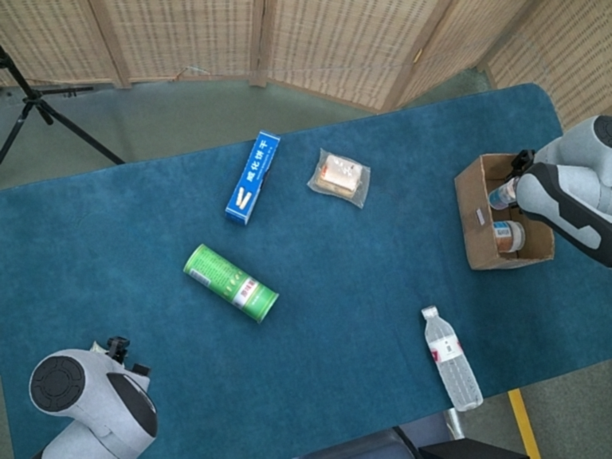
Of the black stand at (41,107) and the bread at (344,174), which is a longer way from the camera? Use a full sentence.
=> Of the pair the black stand at (41,107) and the bread at (344,174), the one farther out is the black stand.
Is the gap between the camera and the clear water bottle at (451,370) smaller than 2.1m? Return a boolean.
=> True
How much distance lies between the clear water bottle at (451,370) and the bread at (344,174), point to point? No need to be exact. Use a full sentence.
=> The estimated distance from the bread at (344,174) to the clear water bottle at (451,370) is 0.5m.
